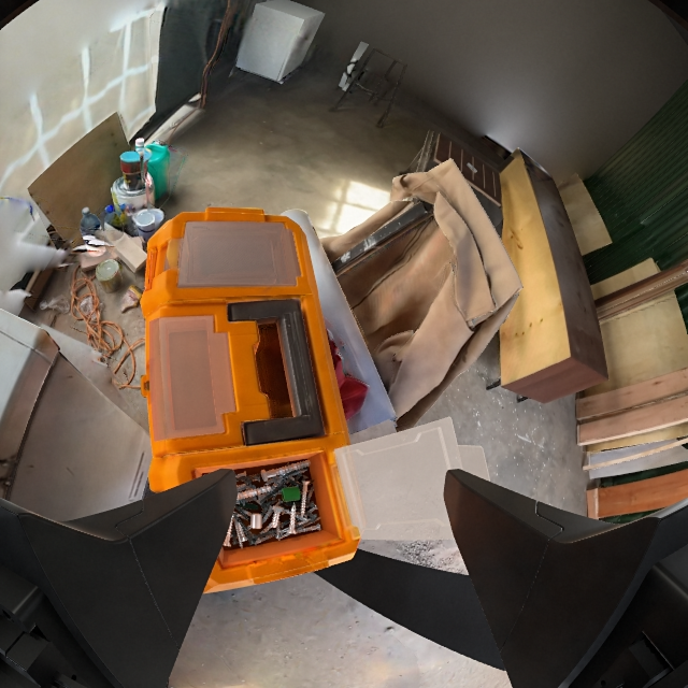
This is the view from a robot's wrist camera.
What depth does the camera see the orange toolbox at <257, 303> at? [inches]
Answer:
14.0 inches
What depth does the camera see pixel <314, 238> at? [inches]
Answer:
23.3 inches
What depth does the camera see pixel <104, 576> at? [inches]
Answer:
1.5 inches
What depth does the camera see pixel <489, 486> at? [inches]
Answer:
3.0 inches
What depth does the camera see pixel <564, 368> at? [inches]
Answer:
48.2 inches
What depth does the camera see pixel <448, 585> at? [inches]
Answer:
19.3 inches
